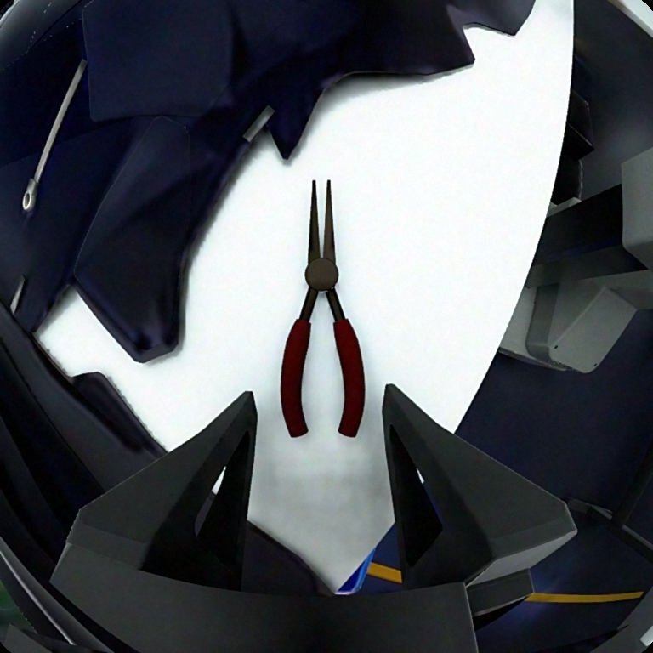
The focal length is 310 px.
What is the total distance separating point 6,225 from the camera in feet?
0.425

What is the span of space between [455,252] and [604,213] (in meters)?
0.503

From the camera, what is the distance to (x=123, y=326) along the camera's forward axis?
0.129m

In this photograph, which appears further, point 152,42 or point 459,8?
point 459,8

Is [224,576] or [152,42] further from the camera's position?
[152,42]

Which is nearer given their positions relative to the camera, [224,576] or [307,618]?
[307,618]

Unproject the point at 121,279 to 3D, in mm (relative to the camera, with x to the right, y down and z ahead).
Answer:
(-98, -22, 126)

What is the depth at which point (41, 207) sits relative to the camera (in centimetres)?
12.4

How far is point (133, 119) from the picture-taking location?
11.2 cm

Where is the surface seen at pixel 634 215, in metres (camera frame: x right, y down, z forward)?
(0.457, -0.164, 0.281)

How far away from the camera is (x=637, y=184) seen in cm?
27.1

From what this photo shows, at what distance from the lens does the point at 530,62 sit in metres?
0.138

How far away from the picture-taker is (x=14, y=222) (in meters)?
0.128

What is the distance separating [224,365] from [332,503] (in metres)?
0.090

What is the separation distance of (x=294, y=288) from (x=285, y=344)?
2.6 centimetres

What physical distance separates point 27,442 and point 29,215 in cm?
14.9

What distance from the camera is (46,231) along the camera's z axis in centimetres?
12.6
